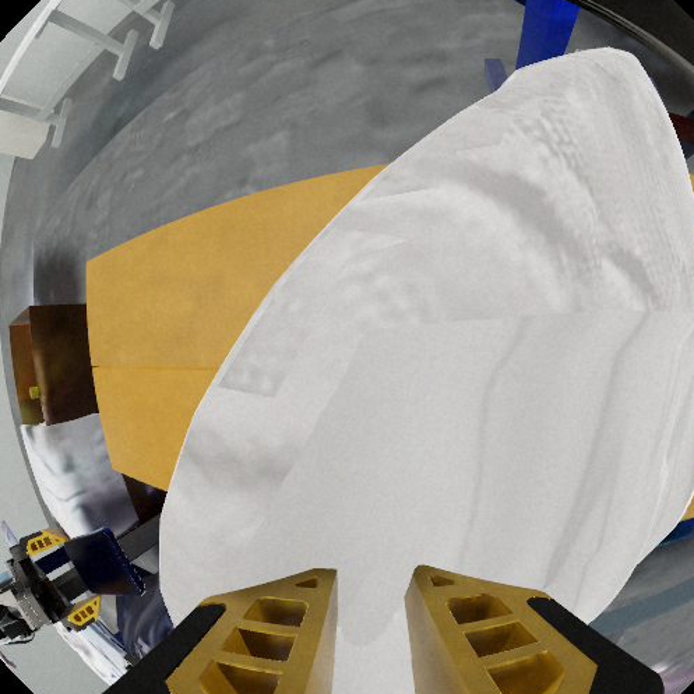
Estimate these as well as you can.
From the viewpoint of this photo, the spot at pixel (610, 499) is 0.136 metres away.
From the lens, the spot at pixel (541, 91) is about 0.069 metres away.
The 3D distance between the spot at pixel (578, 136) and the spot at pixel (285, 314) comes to 0.102 metres.
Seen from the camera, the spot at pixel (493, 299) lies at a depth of 0.064 metres.
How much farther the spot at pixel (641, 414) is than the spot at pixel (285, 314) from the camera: 0.071 metres.
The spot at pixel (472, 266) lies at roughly 0.060 metres from the camera.
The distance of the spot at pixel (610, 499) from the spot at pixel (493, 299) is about 0.179 metres.
